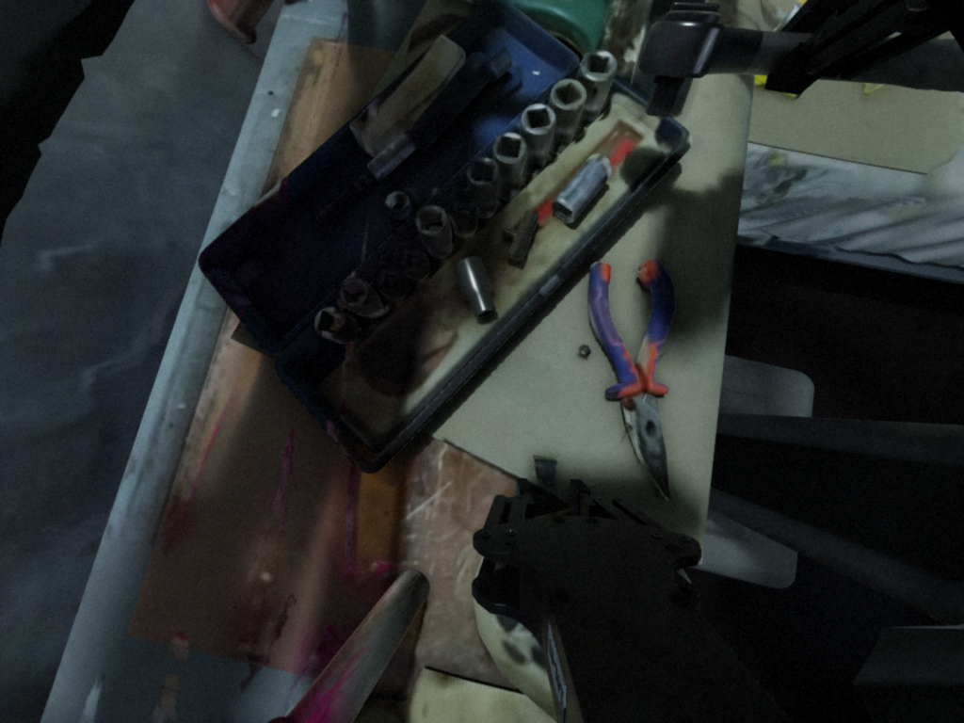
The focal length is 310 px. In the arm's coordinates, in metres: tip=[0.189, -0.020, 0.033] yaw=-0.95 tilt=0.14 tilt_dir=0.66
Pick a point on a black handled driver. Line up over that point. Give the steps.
Black handled driver: at (401, 147)
Going straight down, the gripper lands at: (539, 479)
Gap right in the image ≈ -0.109 m
Gap up in the image ≈ 0.245 m
Image right, in the arm's axes = (cos(yaw), sin(yaw)) = (cos(-0.95), sin(-0.95)) = (0.582, -0.813)
Image up, in the arm's axes = (-sin(yaw), cos(yaw)) = (0.813, 0.582)
Move = gap right · image right + gap up · image up = -0.109 · (0.582, -0.813) + 0.245 · (0.813, 0.582) = (0.136, 0.231) m
New position = tip + move = (0.189, -0.020) + (0.136, 0.231) = (0.325, 0.211) m
Distance to move = √(0.136² + 0.231²) = 0.268 m
Already lined up (within 0.02 m)? 0.268 ≥ 0.02, so no
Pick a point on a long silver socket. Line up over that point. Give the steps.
Long silver socket: at (593, 173)
Going straight down, the gripper lands at: (539, 479)
Gap right in the image ≈ 0.030 m
Gap up in the image ≈ 0.212 m
Image right, in the arm's axes = (cos(yaw), sin(yaw)) = (cos(-0.95), sin(-0.95)) = (0.582, -0.813)
Image up, in the arm's axes = (-sin(yaw), cos(yaw)) = (0.813, 0.582)
Move = gap right · image right + gap up · image up = 0.030 · (0.582, -0.813) + 0.212 · (0.813, 0.582) = (0.190, 0.099) m
New position = tip + move = (0.189, -0.020) + (0.190, 0.099) = (0.379, 0.079) m
Distance to move = √(0.190² + 0.099²) = 0.214 m
Already lined up (within 0.02 m)? 0.214 ≥ 0.02, so no
